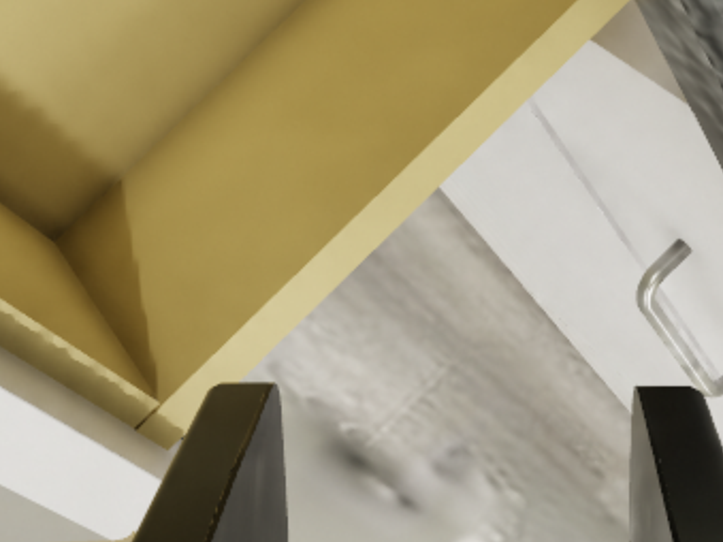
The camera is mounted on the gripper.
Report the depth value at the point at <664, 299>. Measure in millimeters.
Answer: 649mm
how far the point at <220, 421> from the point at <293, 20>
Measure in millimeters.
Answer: 272mm
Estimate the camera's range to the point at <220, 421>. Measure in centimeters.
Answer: 11.6cm
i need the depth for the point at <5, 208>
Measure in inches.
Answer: 14.3in
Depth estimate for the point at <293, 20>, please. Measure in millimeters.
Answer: 374mm
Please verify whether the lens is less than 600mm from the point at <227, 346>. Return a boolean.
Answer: True
